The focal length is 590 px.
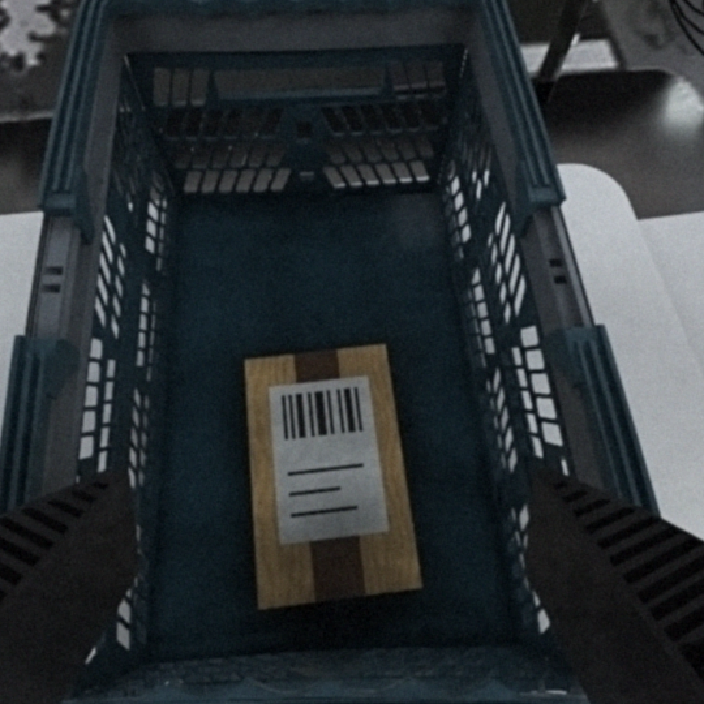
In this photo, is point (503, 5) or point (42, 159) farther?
point (42, 159)

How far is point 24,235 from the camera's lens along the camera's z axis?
1.354 ft

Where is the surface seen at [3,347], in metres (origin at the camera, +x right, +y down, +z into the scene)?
(-0.226, -0.003, 0.383)

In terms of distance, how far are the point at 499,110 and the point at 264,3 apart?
0.116 meters

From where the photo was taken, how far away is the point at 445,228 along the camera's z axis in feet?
1.344

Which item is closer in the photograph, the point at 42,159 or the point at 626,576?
the point at 626,576

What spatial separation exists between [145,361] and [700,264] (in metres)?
0.412

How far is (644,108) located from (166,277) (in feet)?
4.876

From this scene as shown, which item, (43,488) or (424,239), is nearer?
(43,488)

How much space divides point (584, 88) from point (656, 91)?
183 mm

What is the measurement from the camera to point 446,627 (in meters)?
0.325

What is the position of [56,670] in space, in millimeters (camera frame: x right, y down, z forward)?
(-51, 55, 104)

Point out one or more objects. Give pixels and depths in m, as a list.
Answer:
- carton (365, 533): 0.316 m
- dark teal crate (410, 685): 0.163 m

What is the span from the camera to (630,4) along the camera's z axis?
5.242 feet

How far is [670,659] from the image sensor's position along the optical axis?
8.0 cm

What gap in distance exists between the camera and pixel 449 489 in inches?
13.84

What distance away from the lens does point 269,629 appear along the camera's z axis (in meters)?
0.325

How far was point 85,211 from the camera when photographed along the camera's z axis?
0.763ft
